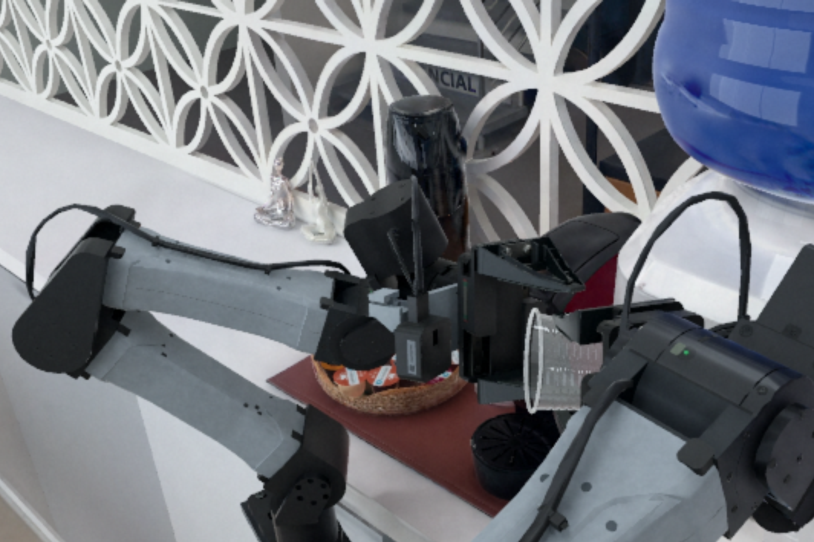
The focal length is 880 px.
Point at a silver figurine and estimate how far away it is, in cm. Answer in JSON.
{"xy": [286, 213], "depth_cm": 163.0}
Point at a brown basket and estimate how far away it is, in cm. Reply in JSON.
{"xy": [418, 394], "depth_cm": 110.2}
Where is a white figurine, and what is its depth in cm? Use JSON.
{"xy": [328, 236], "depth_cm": 155.5}
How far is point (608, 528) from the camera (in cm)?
31.7
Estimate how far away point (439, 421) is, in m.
1.102
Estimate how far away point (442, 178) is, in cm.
118.5
